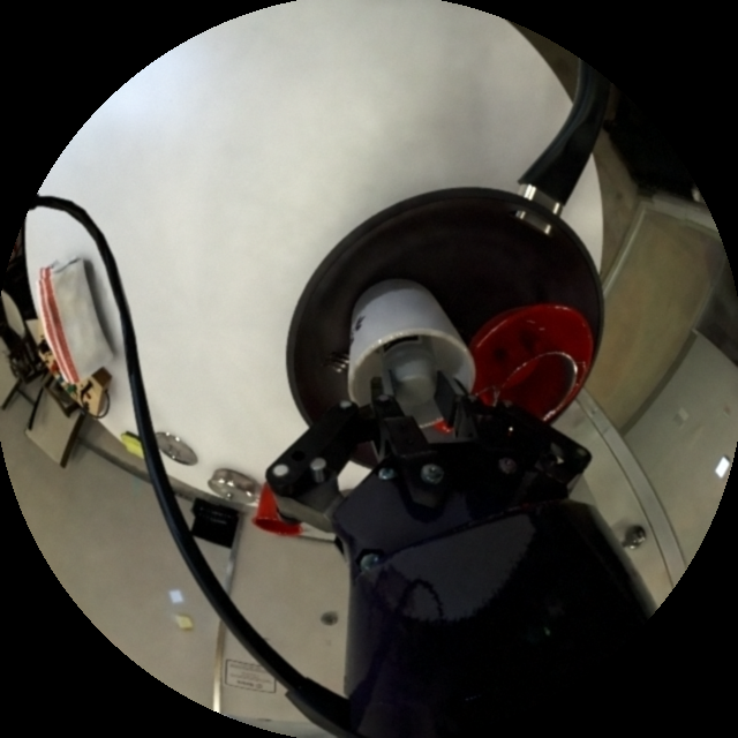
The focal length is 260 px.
Which is at less depth: the white towel at (x=80, y=333) or pixel (x=443, y=152)?
Answer:
pixel (x=443, y=152)
If I'm looking through this camera, how far away is the round metal cookware at (x=231, y=495), in centimetres?
Answer:
about 39.1 cm
Which one is closer to the lens, pixel (x=360, y=254) or pixel (x=442, y=198), in this image?
Answer:
pixel (x=442, y=198)
Which one is closer to the lens, pixel (x=481, y=204) or pixel (x=465, y=420), in this image?
Answer:
pixel (x=465, y=420)
